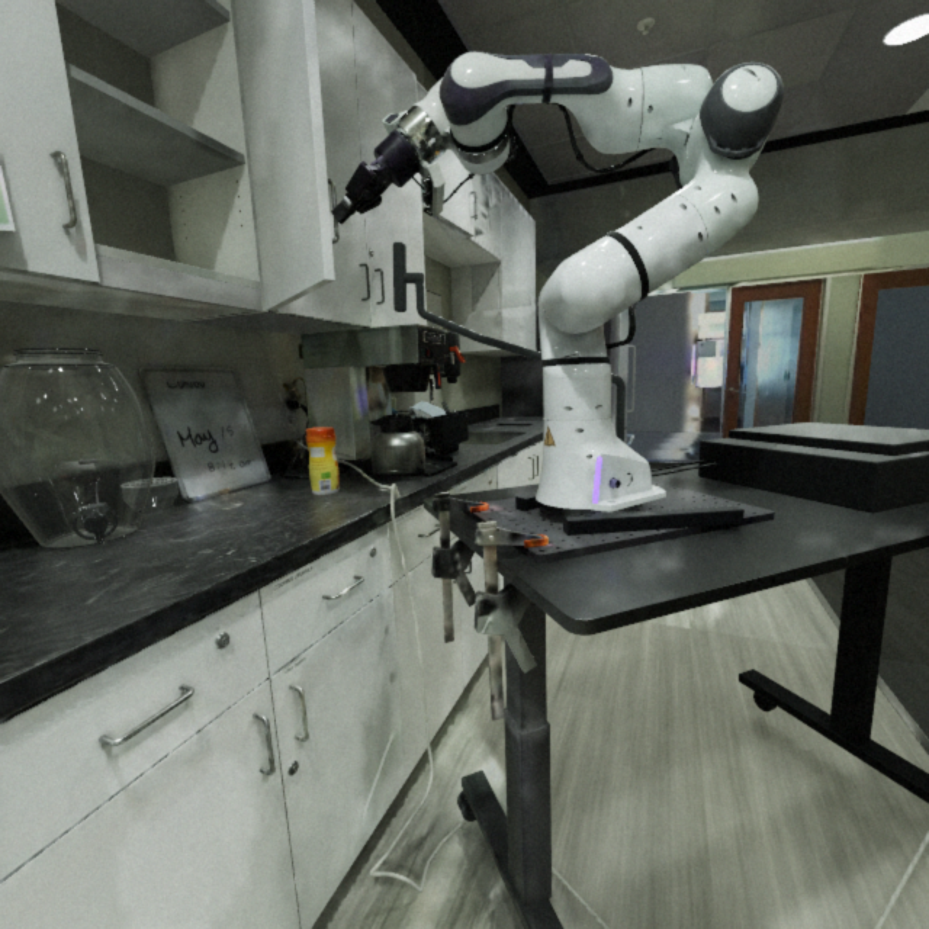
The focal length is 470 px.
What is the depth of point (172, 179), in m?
1.138
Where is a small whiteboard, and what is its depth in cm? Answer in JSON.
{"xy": [190, 418], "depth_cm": 123.7}
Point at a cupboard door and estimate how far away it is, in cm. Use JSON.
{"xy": [304, 227], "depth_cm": 86.3}
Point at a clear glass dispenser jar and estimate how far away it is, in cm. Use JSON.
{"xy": [70, 471], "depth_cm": 80.1}
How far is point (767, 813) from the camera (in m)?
1.186
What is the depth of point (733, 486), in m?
1.027
